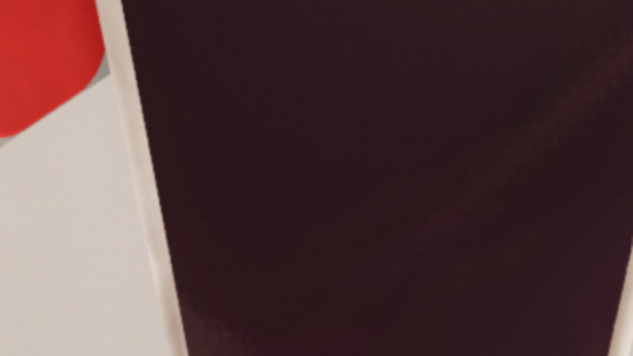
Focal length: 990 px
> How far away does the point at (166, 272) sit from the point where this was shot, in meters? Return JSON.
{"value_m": 0.155}
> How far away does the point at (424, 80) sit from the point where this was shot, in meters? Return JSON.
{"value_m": 0.128}
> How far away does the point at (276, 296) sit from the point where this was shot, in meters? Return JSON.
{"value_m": 0.156}
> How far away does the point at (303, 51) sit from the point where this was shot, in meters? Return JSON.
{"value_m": 0.127}
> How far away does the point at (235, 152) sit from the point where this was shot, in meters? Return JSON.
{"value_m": 0.139}
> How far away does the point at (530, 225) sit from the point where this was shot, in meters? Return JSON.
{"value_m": 0.142}
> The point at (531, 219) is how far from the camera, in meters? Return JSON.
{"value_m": 0.142}
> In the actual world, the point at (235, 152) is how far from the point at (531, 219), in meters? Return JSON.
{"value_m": 0.043}
